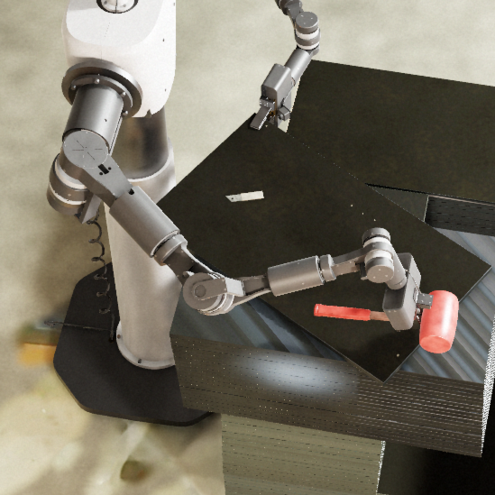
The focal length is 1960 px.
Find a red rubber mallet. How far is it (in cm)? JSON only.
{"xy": [435, 323], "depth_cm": 412.7}
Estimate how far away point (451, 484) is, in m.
4.739
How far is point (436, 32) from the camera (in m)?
5.991
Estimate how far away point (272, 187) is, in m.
4.470
